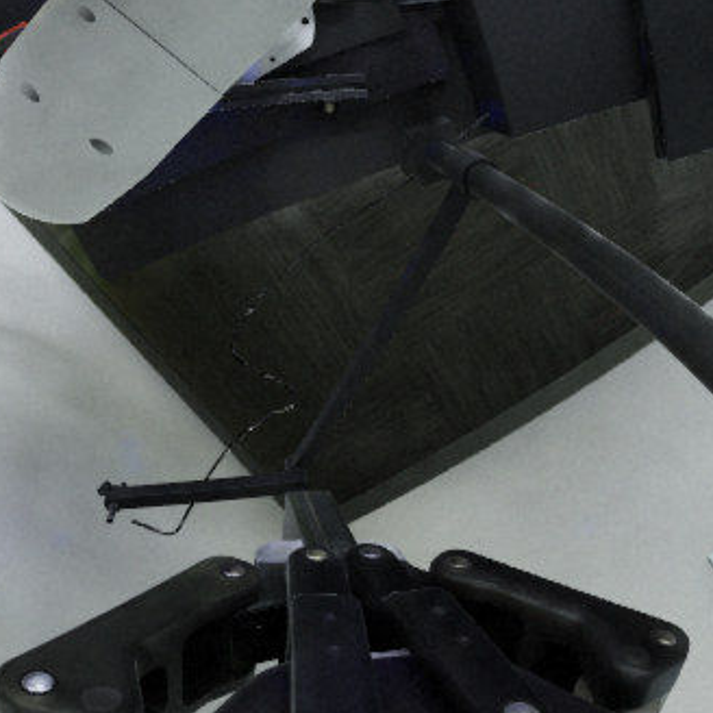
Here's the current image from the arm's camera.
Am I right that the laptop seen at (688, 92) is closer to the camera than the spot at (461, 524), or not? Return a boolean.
True
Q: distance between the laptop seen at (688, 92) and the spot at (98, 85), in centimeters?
Approx. 67.6 cm
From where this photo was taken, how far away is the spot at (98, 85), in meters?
Approx. 0.247 m
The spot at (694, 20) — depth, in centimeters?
Approx. 57.8 cm
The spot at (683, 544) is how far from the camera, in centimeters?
Approx. 144.5 cm
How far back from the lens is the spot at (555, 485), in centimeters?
Approx. 180.7 cm
